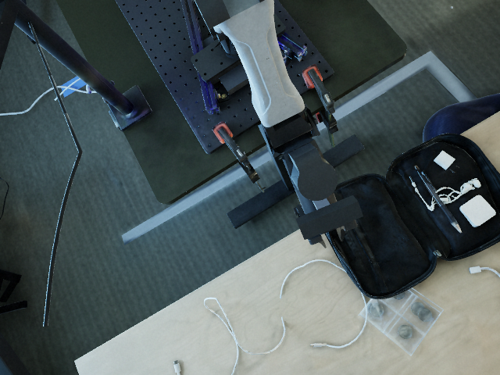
What's the camera's distance to the clear plastic packet @ [408, 312]? Approximately 705 mm.
Using depth, how far is the white charger block @ [477, 205] from the black case @ [405, 254]? Approximately 154 mm.
will need to grip the white charger block @ [477, 205], how wide is it Approximately 47 mm.
